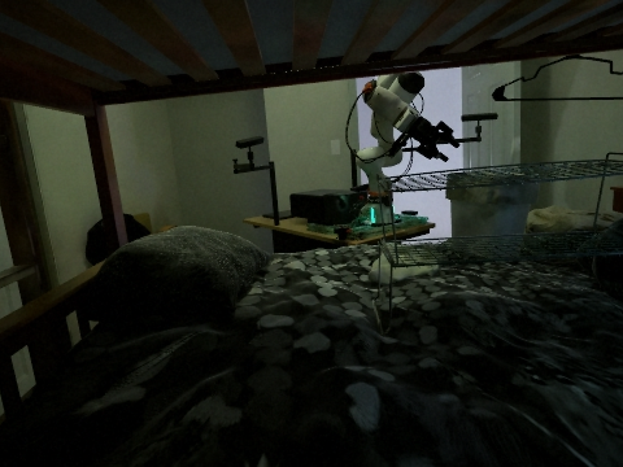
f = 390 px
How far into the scene is the dark speckled pillow at pixel x=135, y=267, counting from the camera, in centimeters? Round it.
About 103 cm

What's the depth to the wire shelf rack at pixel x=608, y=253, in centimeters? Round it.
About 92 cm

please estimate depth for the point at x=280, y=432
Give it in centimeters. Round it.
About 62 cm

depth of the point at x=544, y=382
Give it in centimeters. Round it.
About 73 cm

